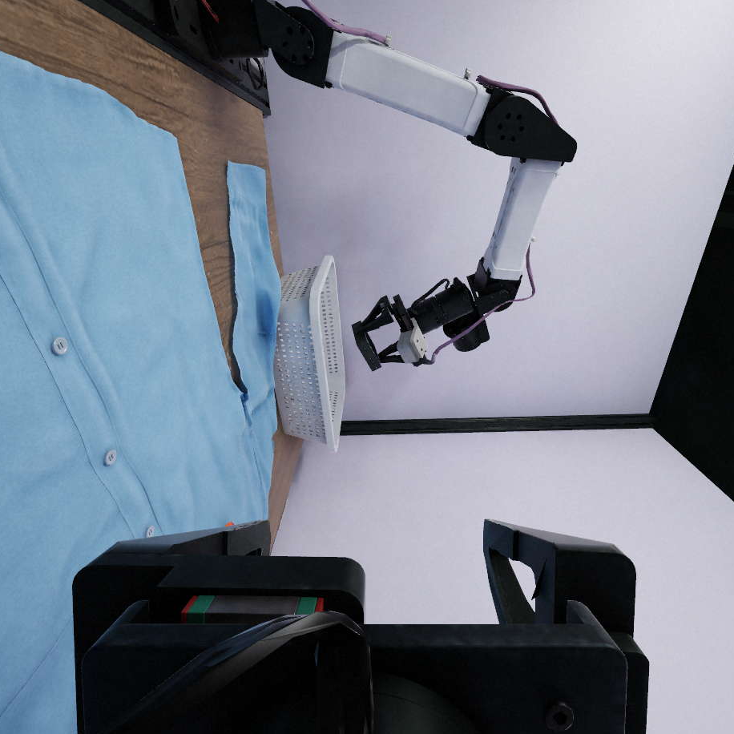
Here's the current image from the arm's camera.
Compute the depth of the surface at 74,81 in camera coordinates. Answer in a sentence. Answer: The distance from the camera to the surface at 74,81 comes out to 0.26 m.
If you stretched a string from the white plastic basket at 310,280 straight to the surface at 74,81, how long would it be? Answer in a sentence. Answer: The distance separating the white plastic basket at 310,280 and the surface at 74,81 is roughly 0.45 m.
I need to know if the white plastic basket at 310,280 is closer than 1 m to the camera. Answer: yes
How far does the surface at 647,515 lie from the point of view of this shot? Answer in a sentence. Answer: From the lens, the surface at 647,515 is about 0.75 m away.
